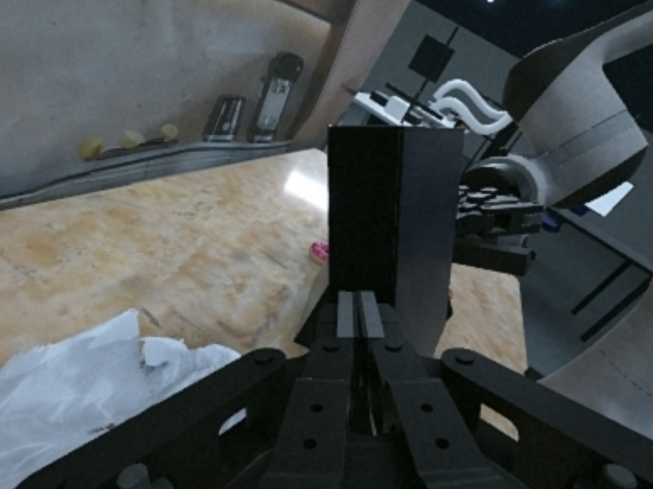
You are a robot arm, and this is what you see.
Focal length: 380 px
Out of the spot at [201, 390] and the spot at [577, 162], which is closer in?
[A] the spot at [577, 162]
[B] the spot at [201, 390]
[B]
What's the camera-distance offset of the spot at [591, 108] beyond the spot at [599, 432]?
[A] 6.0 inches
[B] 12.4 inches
[B]
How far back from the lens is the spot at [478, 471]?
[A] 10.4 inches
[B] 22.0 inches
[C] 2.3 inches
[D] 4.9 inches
[C]
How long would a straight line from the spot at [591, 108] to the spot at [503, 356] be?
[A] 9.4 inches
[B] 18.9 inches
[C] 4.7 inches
[B]
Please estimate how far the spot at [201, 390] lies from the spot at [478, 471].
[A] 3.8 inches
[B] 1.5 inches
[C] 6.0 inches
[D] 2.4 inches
[D]
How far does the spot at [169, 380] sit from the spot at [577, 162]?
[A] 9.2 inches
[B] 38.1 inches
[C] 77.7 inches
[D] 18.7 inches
[D]
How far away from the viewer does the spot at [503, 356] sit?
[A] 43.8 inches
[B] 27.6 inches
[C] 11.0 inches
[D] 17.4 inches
[B]
